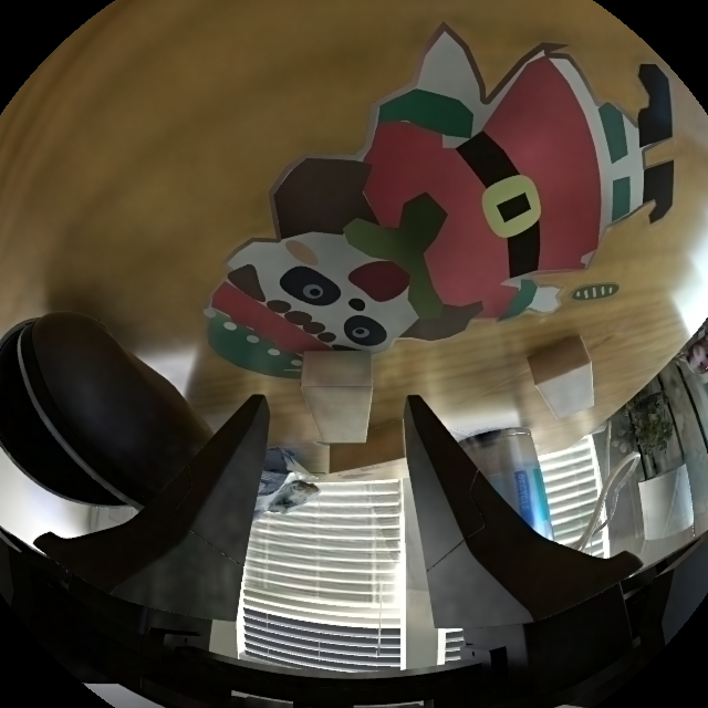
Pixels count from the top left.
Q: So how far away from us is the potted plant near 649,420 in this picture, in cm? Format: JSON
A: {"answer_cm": 86.0}
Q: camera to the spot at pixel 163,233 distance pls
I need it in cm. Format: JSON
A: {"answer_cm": 5.9}
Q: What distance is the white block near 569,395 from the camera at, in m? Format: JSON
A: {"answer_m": 0.115}
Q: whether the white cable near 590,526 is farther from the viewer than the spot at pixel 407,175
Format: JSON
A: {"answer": true}
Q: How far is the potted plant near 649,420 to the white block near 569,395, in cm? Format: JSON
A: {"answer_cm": 152.2}
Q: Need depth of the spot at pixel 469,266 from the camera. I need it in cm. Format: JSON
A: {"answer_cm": 7.1}
